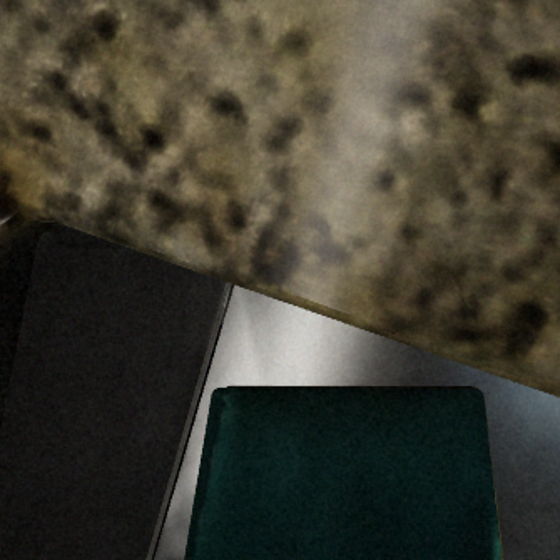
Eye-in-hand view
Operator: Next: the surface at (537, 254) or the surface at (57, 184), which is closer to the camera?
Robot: the surface at (537, 254)
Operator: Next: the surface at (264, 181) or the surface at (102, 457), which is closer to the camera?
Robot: the surface at (264, 181)
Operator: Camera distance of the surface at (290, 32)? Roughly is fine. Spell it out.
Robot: three inches
